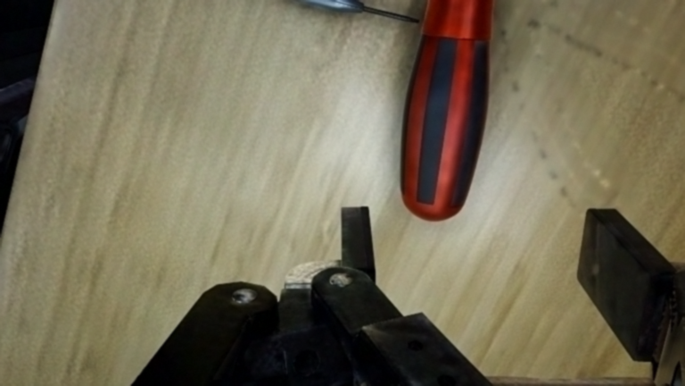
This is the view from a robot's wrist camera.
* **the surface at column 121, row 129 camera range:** 26.3 centimetres.
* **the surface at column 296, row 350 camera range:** 11.8 centimetres.
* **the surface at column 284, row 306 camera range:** 12.4 centimetres.
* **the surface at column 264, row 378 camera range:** 11.7 centimetres.
